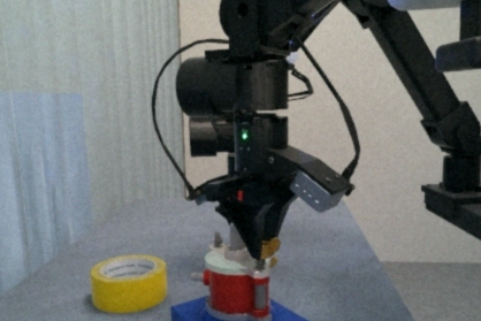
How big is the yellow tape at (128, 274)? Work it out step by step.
Real size ≈ 10.4 cm
Edges: (91, 284), (166, 284)
Size in the image = 166 − 91 = 75 px
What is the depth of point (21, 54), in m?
0.789
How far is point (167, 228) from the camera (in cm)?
101.7
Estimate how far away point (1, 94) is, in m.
0.725
